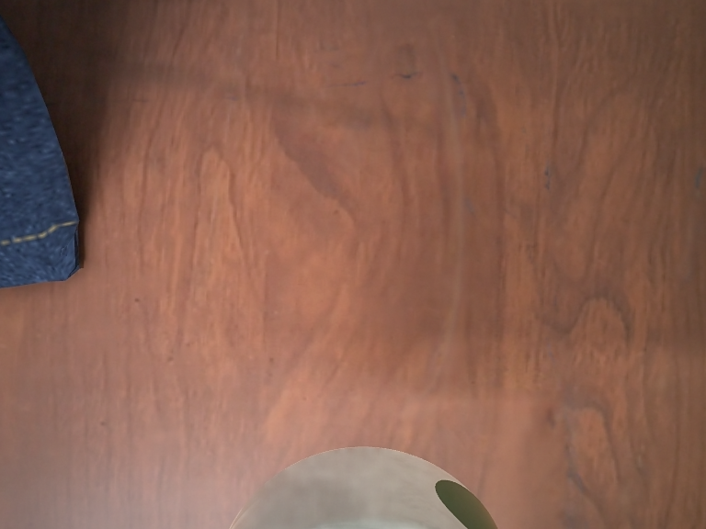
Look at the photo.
From where the picture was taken, the spot at pixel (669, 286) is about 0.17 metres away.
The distance from the camera to the spot at pixel (455, 183) is 0.17 metres.
The depth of the spot at pixel (217, 219) is 0.17 metres.
Between the spot at pixel (280, 477) and the spot at pixel (383, 165), the greater distance from the camera belongs to the spot at pixel (383, 165).
Looking through the camera, the spot at pixel (478, 31) is about 0.17 metres away.
From the lens, the spot at pixel (578, 318) is about 0.17 metres away.
The spot at pixel (383, 165) and the spot at pixel (578, 318) are 0.08 metres apart.
